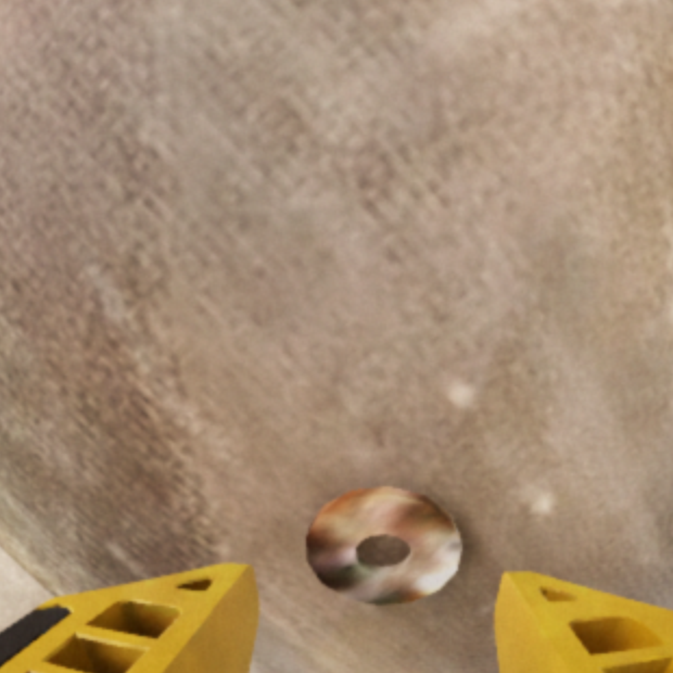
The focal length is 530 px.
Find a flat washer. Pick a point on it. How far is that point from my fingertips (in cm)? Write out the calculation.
Where the fingertips would meet: at (374, 591), depth ≈ 9.2 cm
Flat washer: at (346, 530), depth ≈ 9.6 cm
Forward = object depth - fingertip depth = 9.6 - 9.2 = 0.4 cm
Right of the fingertips ≈ -0.5 cm
Down from the fingertips ≈ -1.1 cm
Straight-line distance = √(forward² + right² + down²) = √(0.4² + (-0.5)² + (-1.1)²) = 1.3 cm
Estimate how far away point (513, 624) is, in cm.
8.1
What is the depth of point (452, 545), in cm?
9.7
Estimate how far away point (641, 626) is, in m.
0.064
